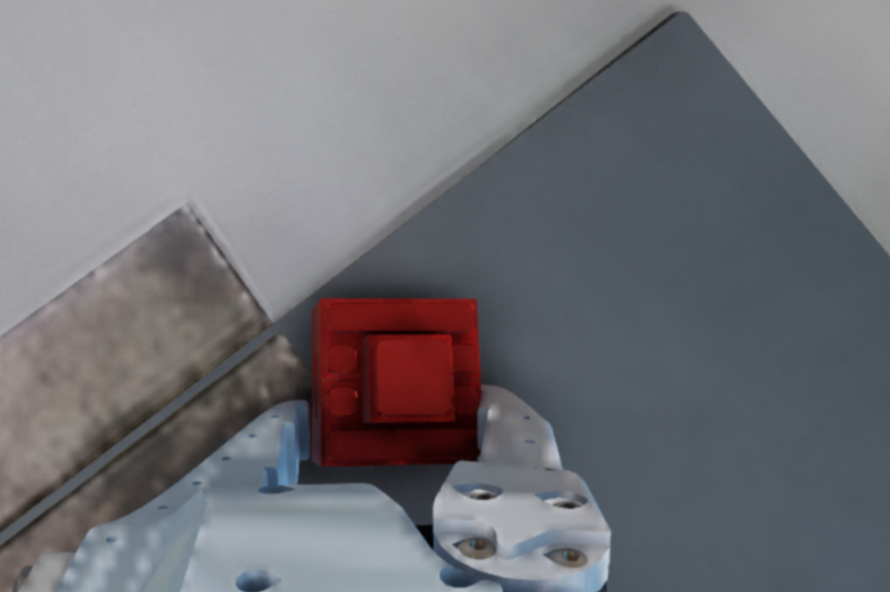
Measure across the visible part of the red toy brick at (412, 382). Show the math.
True size ~ 3.4 cm
Edge pixels: (311, 382), (480, 382)
Apparent size = 480 - 311 = 169 px
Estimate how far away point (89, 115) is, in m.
0.198
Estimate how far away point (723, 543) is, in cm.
19.6
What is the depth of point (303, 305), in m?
0.193
